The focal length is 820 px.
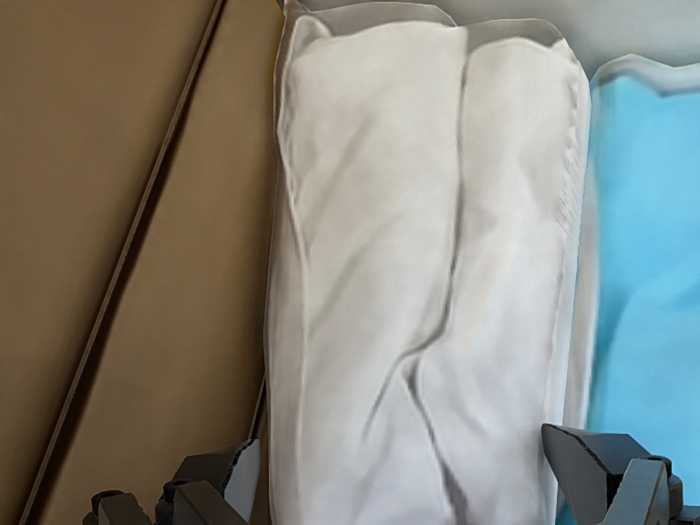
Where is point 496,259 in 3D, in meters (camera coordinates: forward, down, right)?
(0.239, -0.001, 0.043)

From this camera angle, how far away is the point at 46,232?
0.628 ft

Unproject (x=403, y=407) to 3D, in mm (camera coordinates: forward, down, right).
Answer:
(231, 41, 15)

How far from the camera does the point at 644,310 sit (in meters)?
0.264

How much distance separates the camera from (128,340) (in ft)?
0.702

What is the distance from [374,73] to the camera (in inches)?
11.08

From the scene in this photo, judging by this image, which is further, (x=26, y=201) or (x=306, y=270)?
(x=306, y=270)

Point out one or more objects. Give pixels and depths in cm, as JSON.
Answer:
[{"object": "rolled white shirt", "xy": [385, 215], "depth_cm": 26.2}]

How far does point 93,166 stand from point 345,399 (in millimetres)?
95

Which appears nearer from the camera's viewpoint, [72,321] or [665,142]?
[72,321]

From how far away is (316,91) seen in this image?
28.5 centimetres

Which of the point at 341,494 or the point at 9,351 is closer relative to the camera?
the point at 9,351

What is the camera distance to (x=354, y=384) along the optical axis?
0.239 meters

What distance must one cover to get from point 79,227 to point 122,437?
54mm

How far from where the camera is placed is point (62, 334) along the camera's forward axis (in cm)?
19.4

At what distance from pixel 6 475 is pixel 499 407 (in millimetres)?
123

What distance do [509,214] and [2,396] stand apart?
14.9 centimetres

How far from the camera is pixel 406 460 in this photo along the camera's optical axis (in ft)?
0.720
